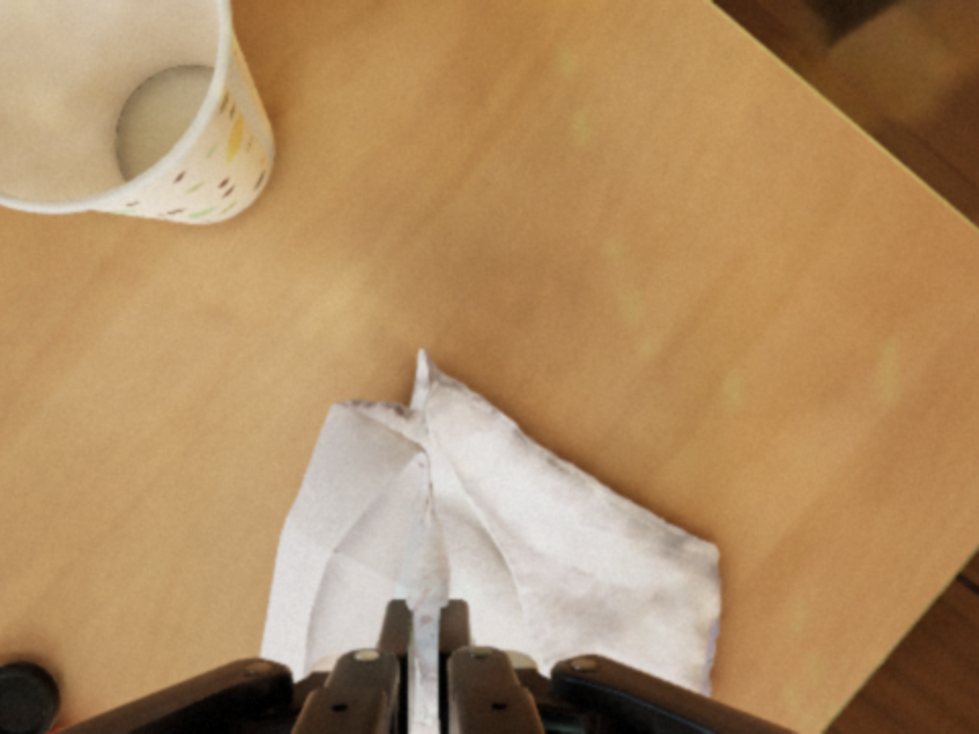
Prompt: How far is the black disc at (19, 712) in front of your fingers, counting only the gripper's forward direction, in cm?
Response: 11 cm

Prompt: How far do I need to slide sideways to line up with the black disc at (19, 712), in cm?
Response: 16 cm to the left

